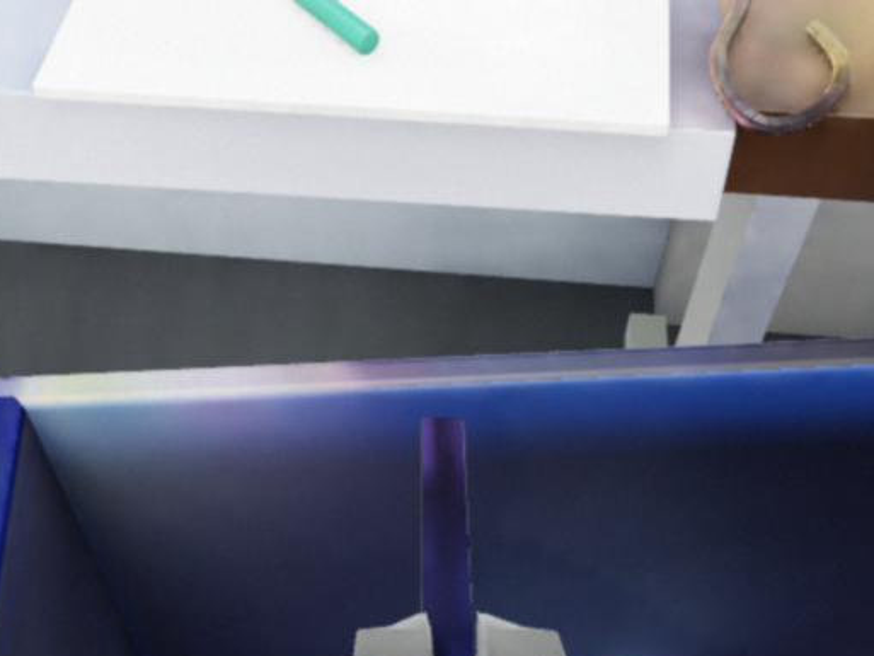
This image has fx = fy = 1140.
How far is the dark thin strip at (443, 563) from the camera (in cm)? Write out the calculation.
Physical size ≈ 1.0 cm
Edge pixels: (421, 564), (470, 562)
Size in pixels = √((470 − 421)² + (564 − 562)²) = 49 px
Distance = focal length × physical size / size in pixels = 1140 × 1.0 / 49 = 23.3 cm
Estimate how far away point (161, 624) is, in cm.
49.4
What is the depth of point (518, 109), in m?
0.355
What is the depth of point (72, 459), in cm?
38.5
